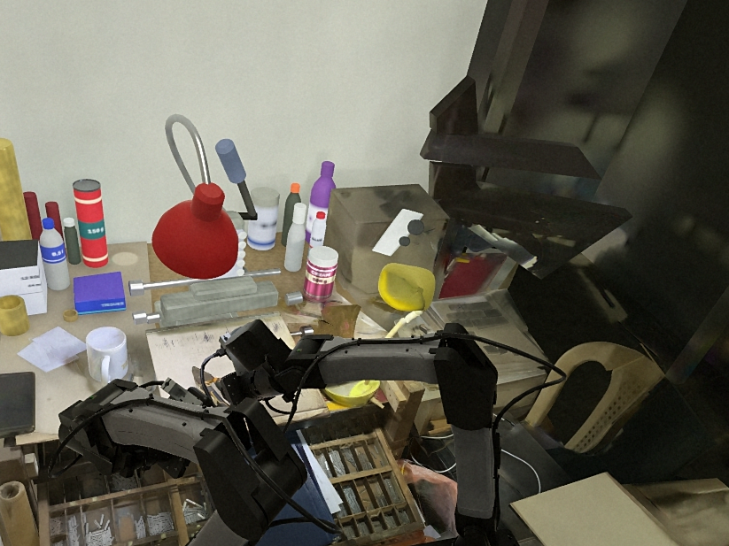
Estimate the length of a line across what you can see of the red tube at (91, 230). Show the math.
Physical span: about 23.9 cm
Edge pixels: (86, 178), (95, 268)
Span in the image = sqrt((95 - 86)^2 + (268 - 178)^2) = 90 px
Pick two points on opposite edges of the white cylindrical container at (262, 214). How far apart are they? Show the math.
Physical span: about 19.2 cm
Edge pixels: (260, 250), (265, 186)
Span in the image = sqrt((265 - 260)^2 + (250 - 186)^2) = 64 px
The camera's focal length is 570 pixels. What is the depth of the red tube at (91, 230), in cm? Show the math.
Depth = focal length * physical span / span in the image = 570 * 23.9 / 90 = 151.4 cm
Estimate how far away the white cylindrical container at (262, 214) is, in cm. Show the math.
Depth = focal length * physical span / span in the image = 570 * 19.2 / 64 = 171.0 cm
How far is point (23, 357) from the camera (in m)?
1.256
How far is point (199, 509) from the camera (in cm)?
129.0
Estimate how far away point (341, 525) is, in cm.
131.0
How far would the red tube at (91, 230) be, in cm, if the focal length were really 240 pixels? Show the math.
Depth = focal length * physical span / span in the image = 240 * 23.9 / 90 = 63.7 cm
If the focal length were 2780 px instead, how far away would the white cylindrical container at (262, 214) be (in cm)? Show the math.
Depth = focal length * physical span / span in the image = 2780 * 19.2 / 64 = 834.0 cm
